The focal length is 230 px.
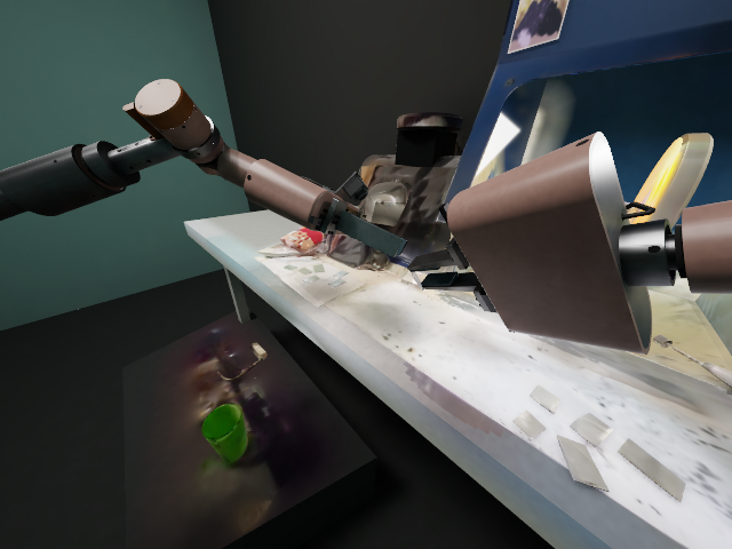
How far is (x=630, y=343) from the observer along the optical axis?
145mm

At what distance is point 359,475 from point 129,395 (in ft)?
2.580

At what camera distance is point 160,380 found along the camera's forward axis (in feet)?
2.651

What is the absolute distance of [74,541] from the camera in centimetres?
63.7

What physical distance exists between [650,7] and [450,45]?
0.647 metres

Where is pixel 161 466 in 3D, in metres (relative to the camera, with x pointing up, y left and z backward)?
(-0.493, 0.525, -0.591)

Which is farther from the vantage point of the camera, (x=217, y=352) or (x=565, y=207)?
(x=217, y=352)

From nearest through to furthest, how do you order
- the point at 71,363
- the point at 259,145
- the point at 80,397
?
the point at 80,397 < the point at 71,363 < the point at 259,145

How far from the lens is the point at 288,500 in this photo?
540 millimetres

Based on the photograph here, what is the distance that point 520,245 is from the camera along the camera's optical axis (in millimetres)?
147

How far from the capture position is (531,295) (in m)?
0.169

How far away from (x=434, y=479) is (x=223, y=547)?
2.054 feet

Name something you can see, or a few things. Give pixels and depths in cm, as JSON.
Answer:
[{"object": "packet", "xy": [301, 237], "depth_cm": 56.3}, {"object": "plate", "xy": [590, 475], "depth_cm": 19.4}, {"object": "green container", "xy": [230, 424], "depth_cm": 63.2}]

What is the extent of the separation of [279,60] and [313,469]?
1.787 metres

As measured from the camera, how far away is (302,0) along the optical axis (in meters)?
1.003

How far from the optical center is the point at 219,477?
57.4 cm

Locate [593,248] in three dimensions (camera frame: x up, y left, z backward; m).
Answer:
(0.014, -0.121, -0.122)

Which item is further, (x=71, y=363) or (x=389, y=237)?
(x=71, y=363)
